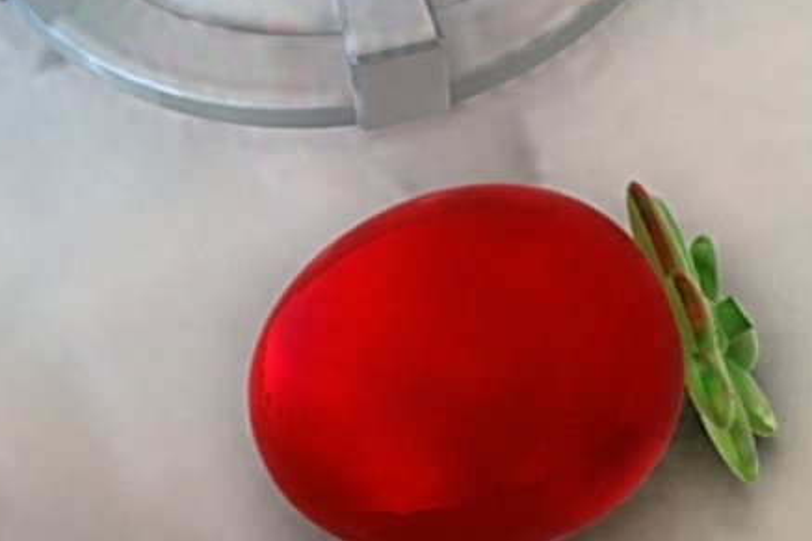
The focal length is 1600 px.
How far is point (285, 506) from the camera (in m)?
0.226
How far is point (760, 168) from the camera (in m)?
0.241
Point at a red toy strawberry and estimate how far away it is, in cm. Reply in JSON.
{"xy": [463, 346], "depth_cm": 18.5}
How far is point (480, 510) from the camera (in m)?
0.188
